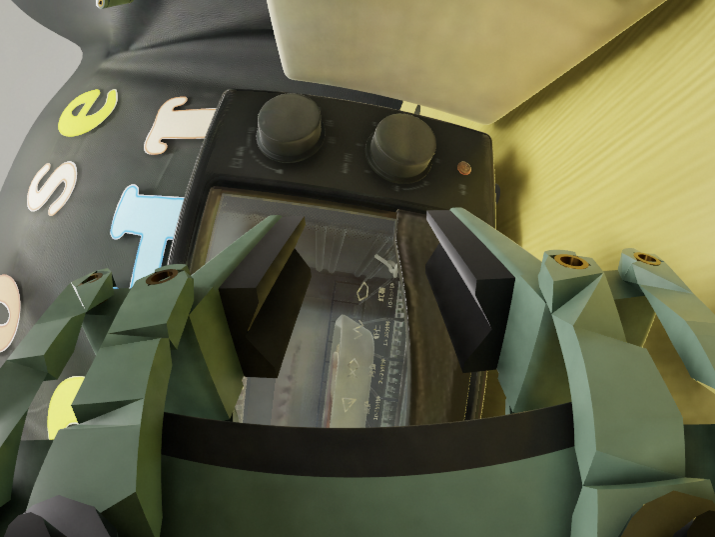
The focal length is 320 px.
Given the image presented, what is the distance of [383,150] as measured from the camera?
0.155 metres

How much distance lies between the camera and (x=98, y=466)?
0.049ft

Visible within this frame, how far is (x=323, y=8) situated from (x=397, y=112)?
0.267 feet

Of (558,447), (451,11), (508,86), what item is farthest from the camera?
(508,86)

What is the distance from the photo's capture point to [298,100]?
0.508ft

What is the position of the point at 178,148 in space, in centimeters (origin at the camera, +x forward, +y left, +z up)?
(71.2, 46.8, 31.2)

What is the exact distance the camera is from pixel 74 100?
68.3 centimetres

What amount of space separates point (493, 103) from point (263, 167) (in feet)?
0.474

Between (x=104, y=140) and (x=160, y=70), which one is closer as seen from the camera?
(x=104, y=140)

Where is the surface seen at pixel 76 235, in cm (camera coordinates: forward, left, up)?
(59.8, 71.4, 8.4)

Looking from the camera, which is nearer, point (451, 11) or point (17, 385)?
point (17, 385)

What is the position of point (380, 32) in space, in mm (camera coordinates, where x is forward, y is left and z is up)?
(128, -11, 115)

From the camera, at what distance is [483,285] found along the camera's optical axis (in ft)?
0.174

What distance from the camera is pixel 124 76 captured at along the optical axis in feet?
2.473

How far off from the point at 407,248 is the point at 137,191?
73.5 cm

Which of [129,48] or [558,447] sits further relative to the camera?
[129,48]

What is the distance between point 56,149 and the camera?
0.634 m

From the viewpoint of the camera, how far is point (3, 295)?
48.7 cm

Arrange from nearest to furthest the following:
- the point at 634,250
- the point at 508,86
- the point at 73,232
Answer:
the point at 634,250 → the point at 508,86 → the point at 73,232

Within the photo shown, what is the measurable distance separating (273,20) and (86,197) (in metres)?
0.834

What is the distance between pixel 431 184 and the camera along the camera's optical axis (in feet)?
0.569

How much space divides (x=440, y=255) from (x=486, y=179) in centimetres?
11.0
